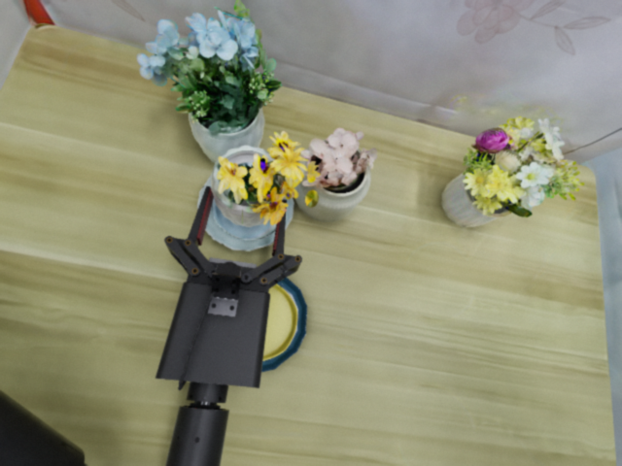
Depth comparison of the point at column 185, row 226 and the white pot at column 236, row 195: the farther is the point at column 185, row 226.
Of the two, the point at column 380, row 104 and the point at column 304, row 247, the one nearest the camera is the point at column 304, row 247.
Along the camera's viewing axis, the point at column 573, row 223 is 59.6 cm out.
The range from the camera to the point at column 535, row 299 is 54.6 cm.
